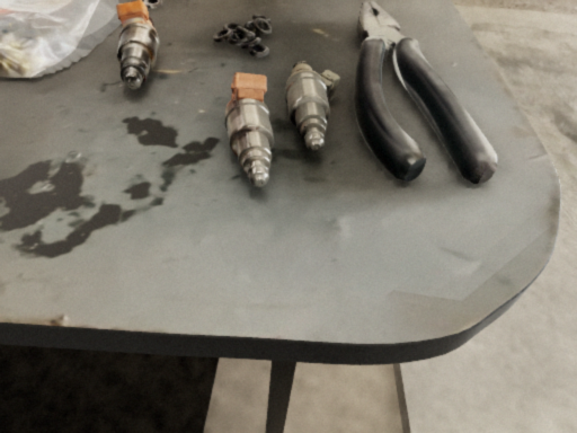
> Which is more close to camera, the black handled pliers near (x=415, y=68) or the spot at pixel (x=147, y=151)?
spot at pixel (x=147, y=151)
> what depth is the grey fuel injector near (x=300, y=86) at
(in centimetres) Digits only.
24.3
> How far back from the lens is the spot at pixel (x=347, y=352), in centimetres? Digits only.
17.1
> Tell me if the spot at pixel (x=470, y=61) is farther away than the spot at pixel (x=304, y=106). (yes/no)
yes
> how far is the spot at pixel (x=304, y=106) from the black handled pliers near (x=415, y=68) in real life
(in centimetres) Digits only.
8.6
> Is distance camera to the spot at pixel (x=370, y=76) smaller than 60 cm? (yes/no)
yes
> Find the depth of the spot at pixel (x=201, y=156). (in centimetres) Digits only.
23.3
